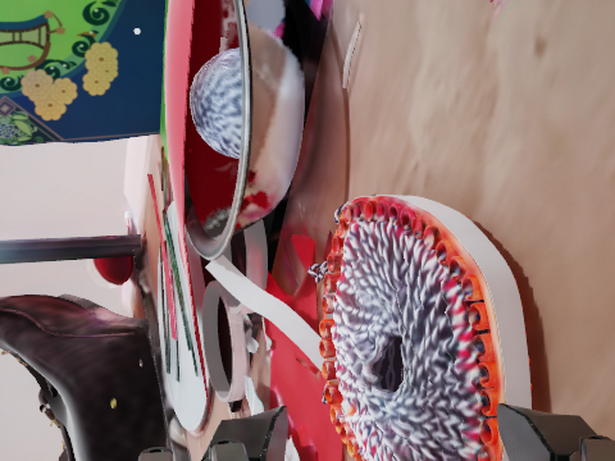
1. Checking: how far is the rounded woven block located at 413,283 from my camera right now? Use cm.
28.5cm
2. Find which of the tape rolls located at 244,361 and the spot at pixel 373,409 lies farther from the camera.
the tape rolls located at 244,361
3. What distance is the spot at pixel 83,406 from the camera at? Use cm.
75.2cm
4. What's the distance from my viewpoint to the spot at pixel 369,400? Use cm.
31.5cm
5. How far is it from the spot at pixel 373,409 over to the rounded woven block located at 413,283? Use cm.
5.7cm
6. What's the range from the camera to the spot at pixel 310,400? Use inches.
17.4in
